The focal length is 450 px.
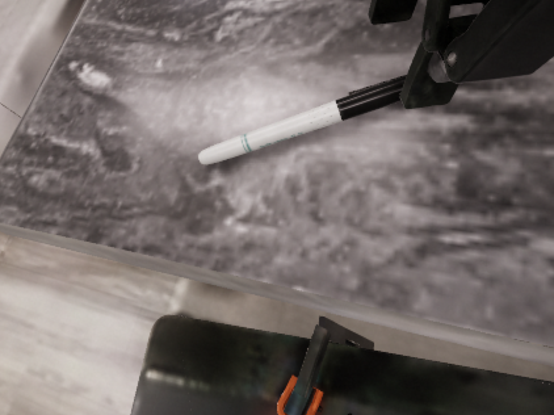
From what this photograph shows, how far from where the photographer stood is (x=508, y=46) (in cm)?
13.2

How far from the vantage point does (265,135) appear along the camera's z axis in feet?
0.828

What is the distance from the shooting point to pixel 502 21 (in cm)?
12.3

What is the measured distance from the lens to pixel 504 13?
122mm

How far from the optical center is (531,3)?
112 millimetres

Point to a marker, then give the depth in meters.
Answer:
[317,117], 0.245 meters

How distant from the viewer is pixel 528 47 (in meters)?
0.135

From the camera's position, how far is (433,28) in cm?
16.0
